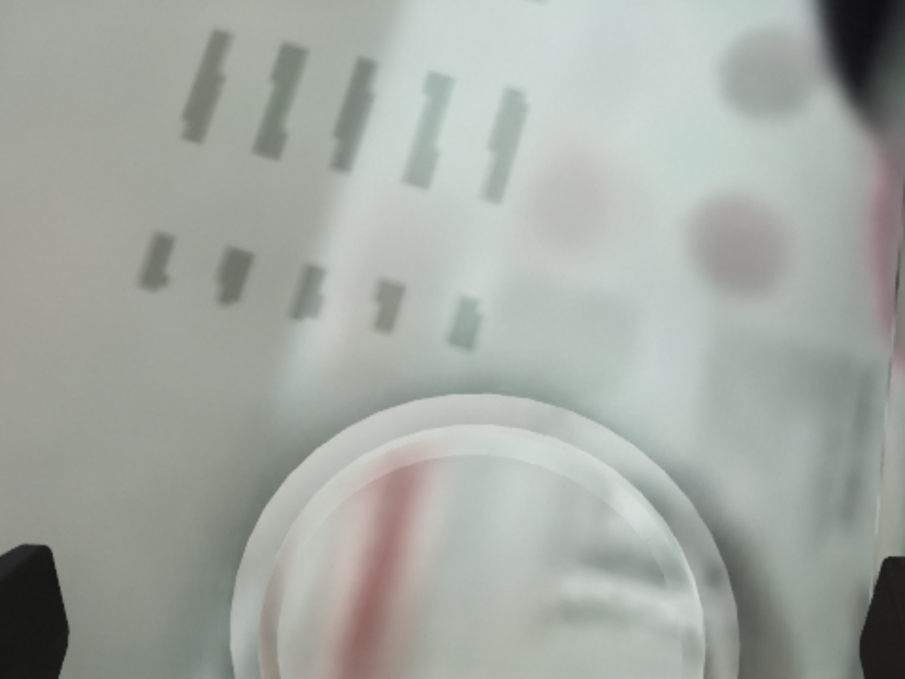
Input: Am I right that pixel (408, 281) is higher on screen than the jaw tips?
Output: yes
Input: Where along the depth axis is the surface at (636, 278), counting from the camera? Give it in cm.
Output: 16.2
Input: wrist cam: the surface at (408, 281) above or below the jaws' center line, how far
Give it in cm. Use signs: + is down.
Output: -0.8
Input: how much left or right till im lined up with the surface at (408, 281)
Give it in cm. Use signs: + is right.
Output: -1.0
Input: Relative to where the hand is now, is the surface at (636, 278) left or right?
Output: right
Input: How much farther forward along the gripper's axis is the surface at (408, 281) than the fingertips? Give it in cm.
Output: 6.2
